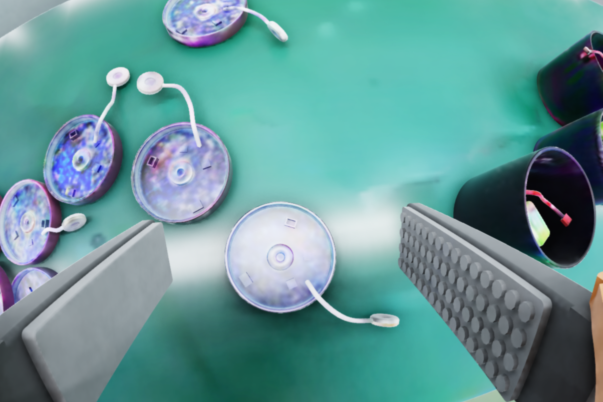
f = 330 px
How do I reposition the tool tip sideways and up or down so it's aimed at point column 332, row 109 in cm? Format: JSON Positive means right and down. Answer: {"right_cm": 3.3, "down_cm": -5.0}
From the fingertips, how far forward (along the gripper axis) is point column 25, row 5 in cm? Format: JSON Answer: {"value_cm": 17.8}
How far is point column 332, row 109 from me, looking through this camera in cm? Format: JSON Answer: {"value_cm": 19.0}
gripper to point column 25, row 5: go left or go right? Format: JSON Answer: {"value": "left"}
